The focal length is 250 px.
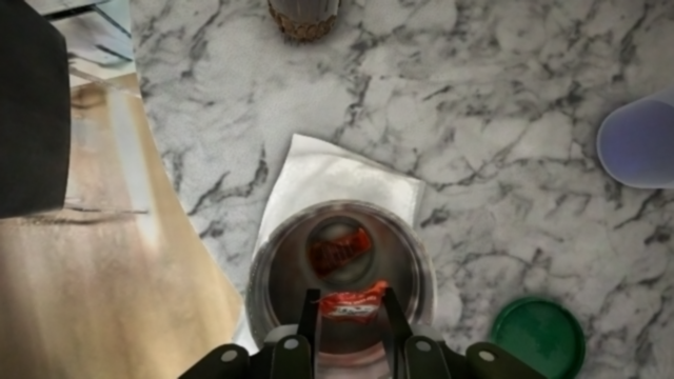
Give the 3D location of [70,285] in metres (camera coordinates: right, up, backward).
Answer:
(-1.041, -0.376, -0.990)

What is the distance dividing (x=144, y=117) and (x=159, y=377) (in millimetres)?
1015

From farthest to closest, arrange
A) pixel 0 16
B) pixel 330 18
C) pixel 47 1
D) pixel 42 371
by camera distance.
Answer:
1. pixel 42 371
2. pixel 47 1
3. pixel 0 16
4. pixel 330 18

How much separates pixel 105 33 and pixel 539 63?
1054mm

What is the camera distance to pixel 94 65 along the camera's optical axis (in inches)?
33.45

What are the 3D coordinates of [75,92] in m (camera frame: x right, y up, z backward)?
(-1.062, 0.395, -1.030)

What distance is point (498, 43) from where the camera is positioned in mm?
265

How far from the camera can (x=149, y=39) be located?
0.267m

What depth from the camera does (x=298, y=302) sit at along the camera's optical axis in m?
0.184

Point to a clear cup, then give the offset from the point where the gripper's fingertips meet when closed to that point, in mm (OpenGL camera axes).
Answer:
(302, 28), offset (-40, 214, -111)

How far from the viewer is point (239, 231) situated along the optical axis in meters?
0.256

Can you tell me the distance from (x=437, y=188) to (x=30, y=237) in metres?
1.519

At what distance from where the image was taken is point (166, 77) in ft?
0.870

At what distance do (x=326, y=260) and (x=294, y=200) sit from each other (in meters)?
0.066

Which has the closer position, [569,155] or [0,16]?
[569,155]

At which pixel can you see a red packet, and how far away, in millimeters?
(323, 264), 240 millimeters

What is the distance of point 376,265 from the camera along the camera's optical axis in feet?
0.759

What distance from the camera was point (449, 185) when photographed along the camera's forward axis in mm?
258

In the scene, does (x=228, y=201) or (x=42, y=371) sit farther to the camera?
(x=42, y=371)
